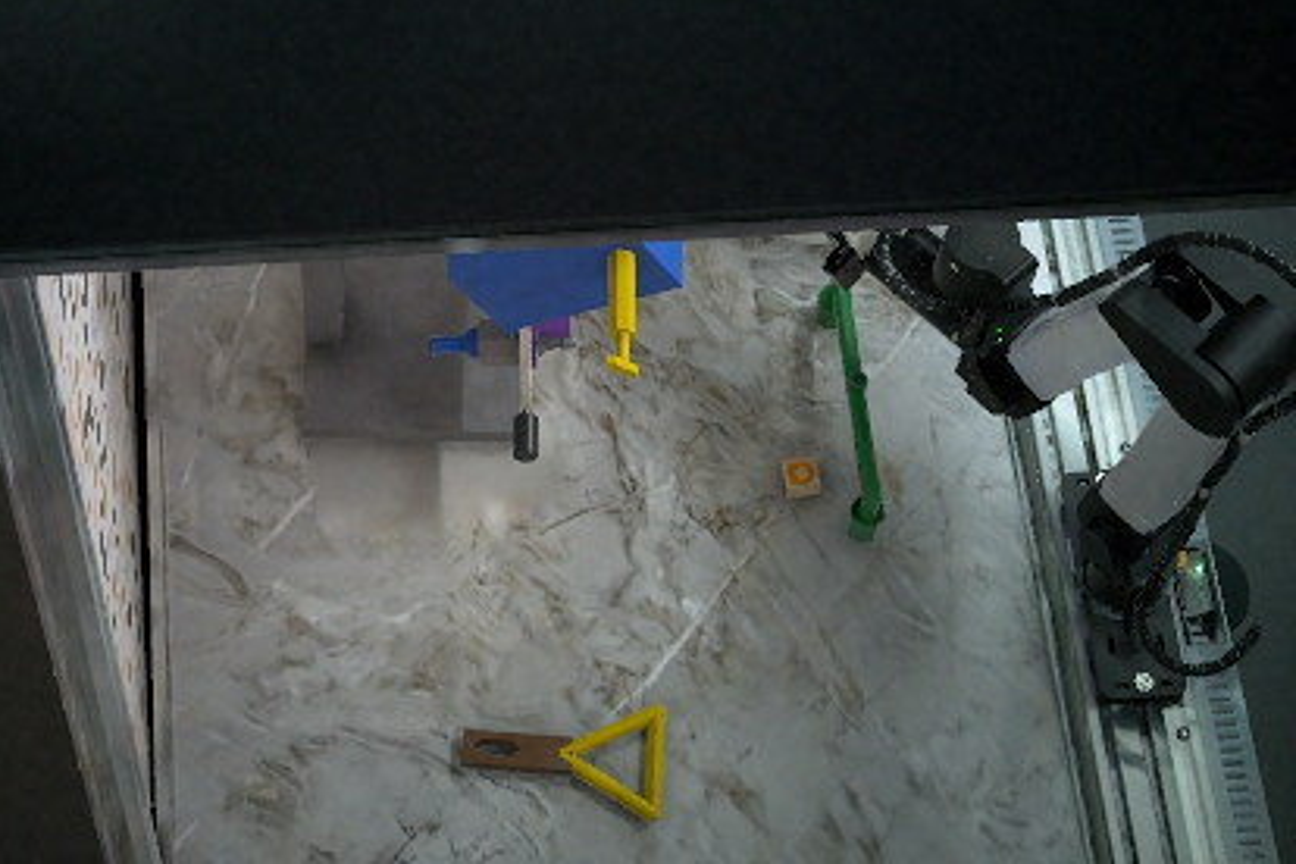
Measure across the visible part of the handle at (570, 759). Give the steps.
Real span ~ 15.6 cm
Endpoints: (463, 754), (663, 764)
Apparent span = sqrt((663 - 463)**2 + (764 - 754)**2) = 200 px
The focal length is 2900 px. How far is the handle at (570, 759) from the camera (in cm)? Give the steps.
Depth = focal length * real span / apparent span = 2900 * 15.6 / 200 = 226.2 cm
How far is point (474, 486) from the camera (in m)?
2.38
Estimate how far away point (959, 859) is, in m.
2.24
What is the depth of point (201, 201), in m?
1.12
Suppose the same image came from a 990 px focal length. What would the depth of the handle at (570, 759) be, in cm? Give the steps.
Depth = focal length * real span / apparent span = 990 * 15.6 / 200 = 77.2 cm
